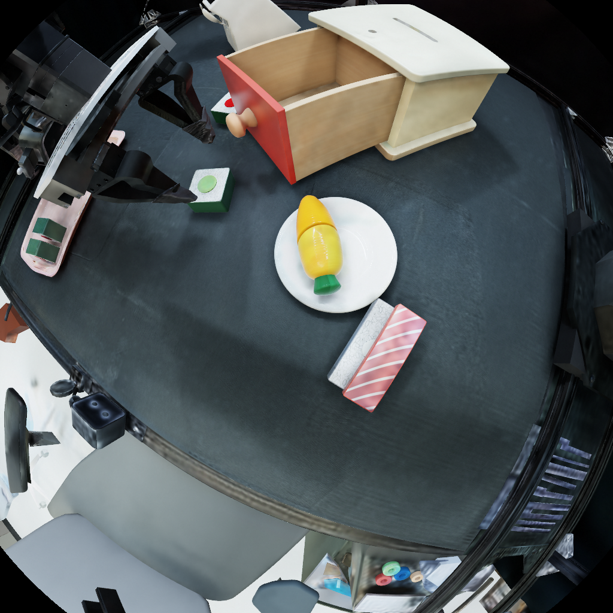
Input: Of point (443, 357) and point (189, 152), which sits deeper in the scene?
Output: point (189, 152)
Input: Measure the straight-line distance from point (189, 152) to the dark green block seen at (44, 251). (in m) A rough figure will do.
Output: approximately 0.22 m
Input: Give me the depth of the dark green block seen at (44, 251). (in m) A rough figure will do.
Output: approximately 0.21 m
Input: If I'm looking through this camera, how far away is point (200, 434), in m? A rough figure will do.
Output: approximately 0.21 m
